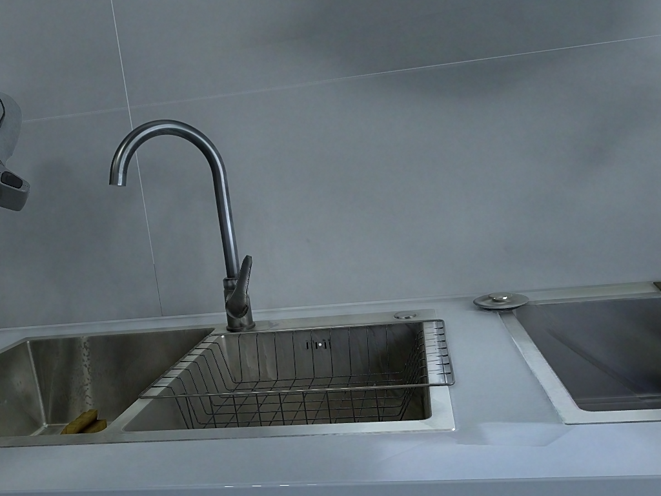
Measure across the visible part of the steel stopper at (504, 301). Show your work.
Physical size ≈ 8.6 cm
Opposite edges: (473, 301), (527, 301)
Size in the image = 527 − 473 = 54 px
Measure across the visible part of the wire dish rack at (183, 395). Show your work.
Physical size ≈ 39.5 cm
Opposite edges: (147, 387), (453, 367)
Size in the image = √((453 − 147)² + (387 − 367)²) = 307 px
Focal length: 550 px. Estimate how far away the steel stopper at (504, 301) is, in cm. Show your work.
Depth = focal length × physical size ÷ size in the image = 550 × 8.6 ÷ 54 = 87.6 cm
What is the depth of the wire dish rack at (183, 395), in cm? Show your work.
Depth = focal length × physical size ÷ size in the image = 550 × 39.5 ÷ 307 = 70.8 cm
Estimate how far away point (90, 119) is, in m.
1.049
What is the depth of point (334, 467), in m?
0.490
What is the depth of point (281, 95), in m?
0.994
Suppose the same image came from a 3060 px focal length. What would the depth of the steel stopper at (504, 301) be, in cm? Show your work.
Depth = focal length × physical size ÷ size in the image = 3060 × 8.6 ÷ 54 = 487.3 cm
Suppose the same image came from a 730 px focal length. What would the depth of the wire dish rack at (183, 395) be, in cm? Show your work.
Depth = focal length × physical size ÷ size in the image = 730 × 39.5 ÷ 307 = 93.9 cm
